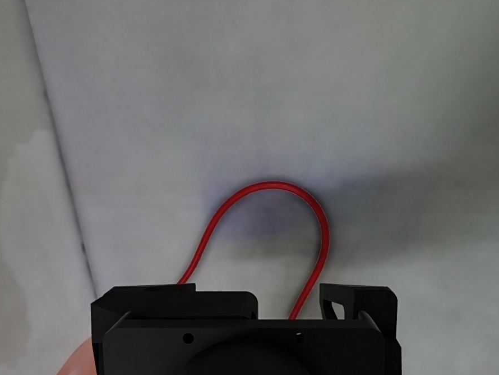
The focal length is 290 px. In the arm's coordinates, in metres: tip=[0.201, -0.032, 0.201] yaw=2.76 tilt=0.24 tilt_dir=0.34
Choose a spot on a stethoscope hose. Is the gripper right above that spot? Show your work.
Stethoscope hose: pixel (296, 310)
Spot straight below the gripper: (280, 235)
Offset right in the picture ≈ 0.021 m
Offset up in the picture ≈ -0.084 m
Picture right, in the arm's axes = (cos(yaw), sin(yaw)) = (cos(2.76), sin(2.76)) = (-0.928, 0.372)
Picture up, in the arm's axes = (-sin(yaw), cos(yaw)) = (-0.372, -0.928)
Move = offset right × picture right + offset up × picture up = 0.021 × (-0.928, 0.372) + (-0.084) × (-0.372, -0.928) = (0.012, 0.086) m
Target = tip + move = (0.201, -0.032) + (0.012, 0.086) = (0.213, 0.054) m
Length of the move = √(0.012² + 0.086²) = 0.087 m
Lined up (within 0.02 m)? 0.087 ≥ 0.02, so no
